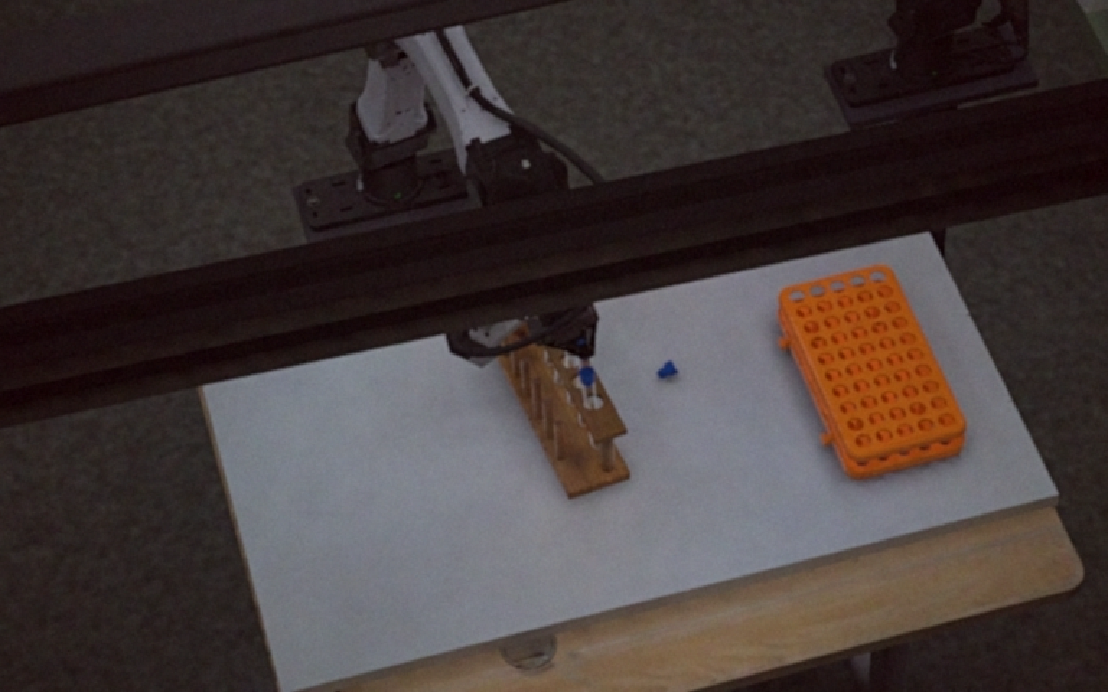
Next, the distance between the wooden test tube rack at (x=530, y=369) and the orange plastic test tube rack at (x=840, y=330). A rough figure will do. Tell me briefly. About 0.3 meters.
